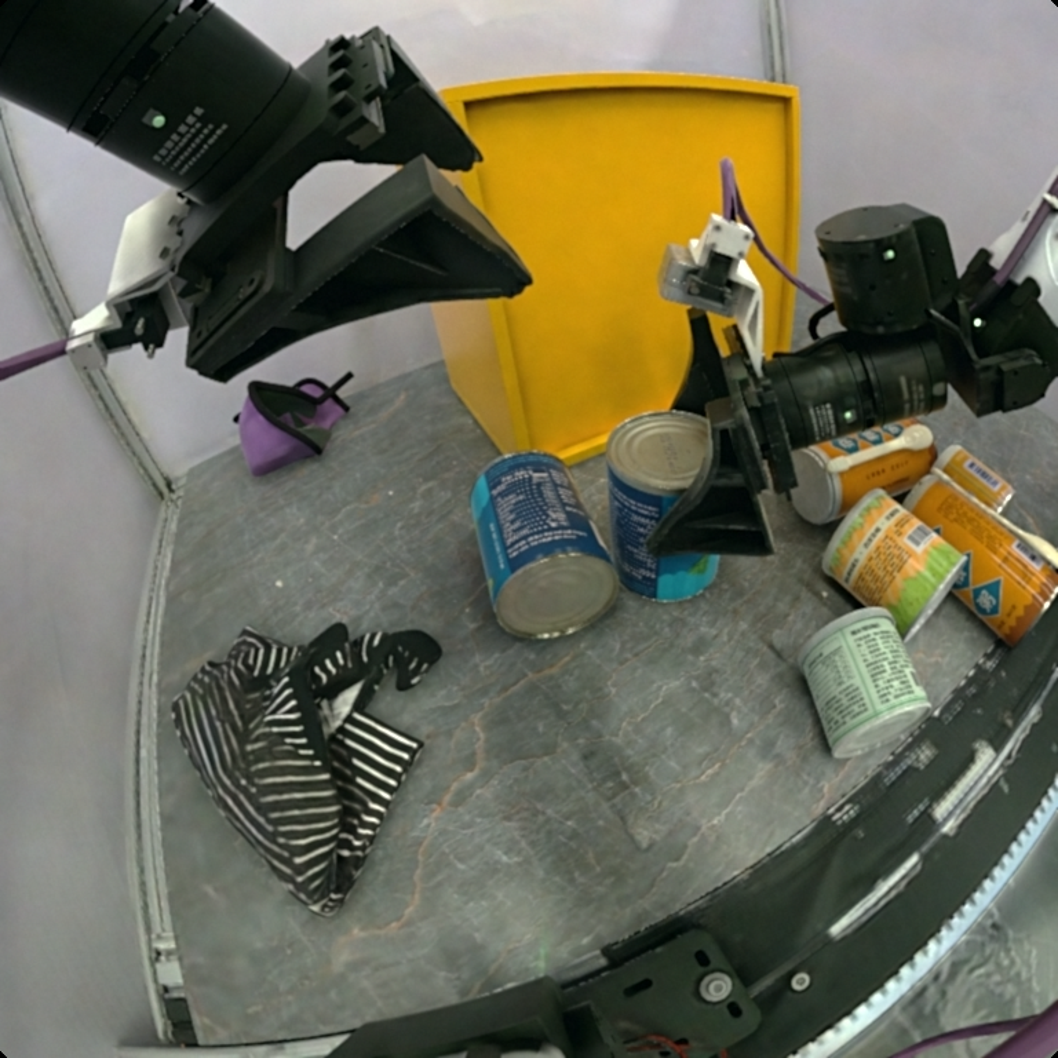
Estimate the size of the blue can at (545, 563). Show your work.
Real span ≈ 13.9 cm
Endpoints: (509, 453), (569, 633)
Span in the image = √((569 - 509)² + (633 - 453)²) = 190 px
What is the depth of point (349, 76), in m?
0.109
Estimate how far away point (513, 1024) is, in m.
0.085
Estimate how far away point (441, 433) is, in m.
0.576
